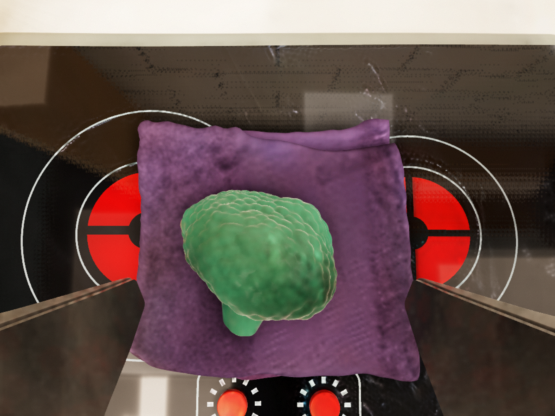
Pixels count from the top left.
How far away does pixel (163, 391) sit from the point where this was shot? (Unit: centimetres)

Approximately 14.7 cm.

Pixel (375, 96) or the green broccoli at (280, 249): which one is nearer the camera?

It's the green broccoli at (280, 249).

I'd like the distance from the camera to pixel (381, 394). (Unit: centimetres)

14.7 cm from the camera.

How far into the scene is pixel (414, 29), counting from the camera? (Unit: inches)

About 6.7 in from the camera.

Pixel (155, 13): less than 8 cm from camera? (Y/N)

N

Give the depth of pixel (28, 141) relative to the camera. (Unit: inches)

6.3 in.

